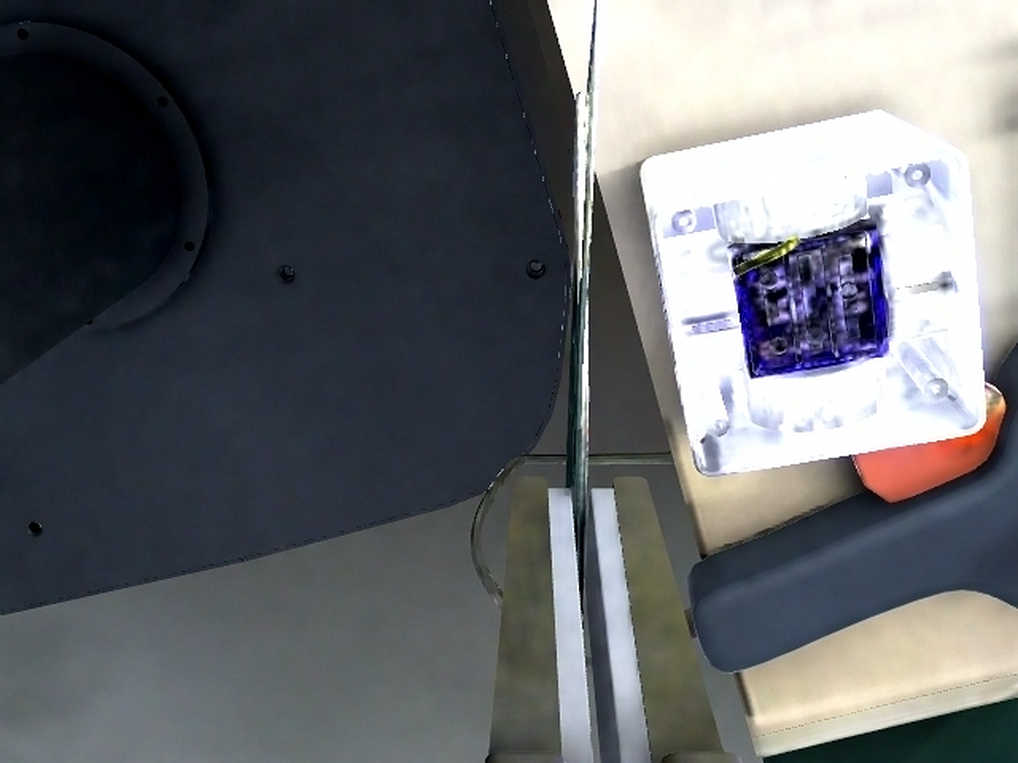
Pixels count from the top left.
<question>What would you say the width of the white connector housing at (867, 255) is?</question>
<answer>77 mm</answer>
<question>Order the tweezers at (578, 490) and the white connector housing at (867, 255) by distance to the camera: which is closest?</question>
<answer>The tweezers</answer>
